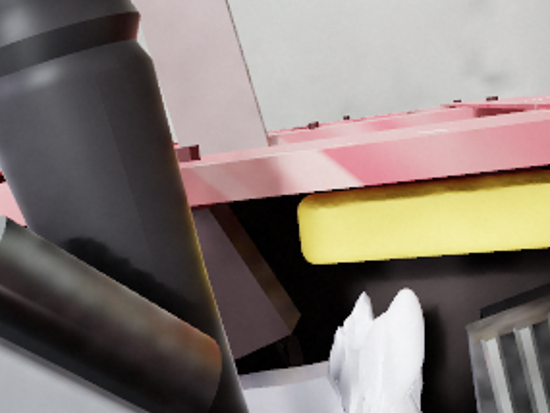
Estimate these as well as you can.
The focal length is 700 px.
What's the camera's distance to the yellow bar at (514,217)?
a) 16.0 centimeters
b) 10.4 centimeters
a) 16.0 centimeters

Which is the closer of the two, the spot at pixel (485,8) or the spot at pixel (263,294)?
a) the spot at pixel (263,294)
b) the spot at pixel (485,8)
a) the spot at pixel (263,294)

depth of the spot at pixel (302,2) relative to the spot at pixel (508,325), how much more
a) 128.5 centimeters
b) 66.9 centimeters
b) 66.9 centimeters

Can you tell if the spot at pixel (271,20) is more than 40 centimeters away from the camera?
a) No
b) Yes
b) Yes

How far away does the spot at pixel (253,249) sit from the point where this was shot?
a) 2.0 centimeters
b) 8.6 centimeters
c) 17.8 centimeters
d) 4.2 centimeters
c) 17.8 centimeters

